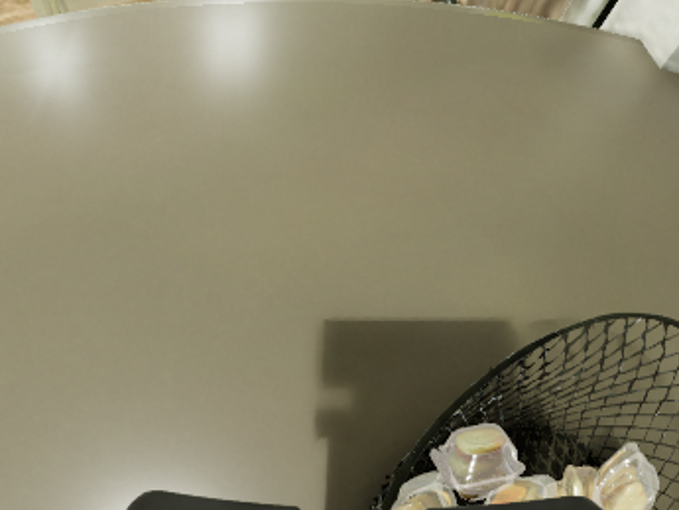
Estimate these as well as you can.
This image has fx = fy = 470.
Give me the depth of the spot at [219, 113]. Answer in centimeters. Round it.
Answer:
~31 cm.
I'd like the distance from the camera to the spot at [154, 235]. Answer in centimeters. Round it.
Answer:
~26 cm.
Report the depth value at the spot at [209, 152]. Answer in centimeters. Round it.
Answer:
~29 cm.
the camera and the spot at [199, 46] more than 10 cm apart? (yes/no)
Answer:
Yes.
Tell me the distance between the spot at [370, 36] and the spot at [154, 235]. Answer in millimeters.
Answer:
~241 mm.
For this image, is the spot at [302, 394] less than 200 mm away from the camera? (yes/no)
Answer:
No.
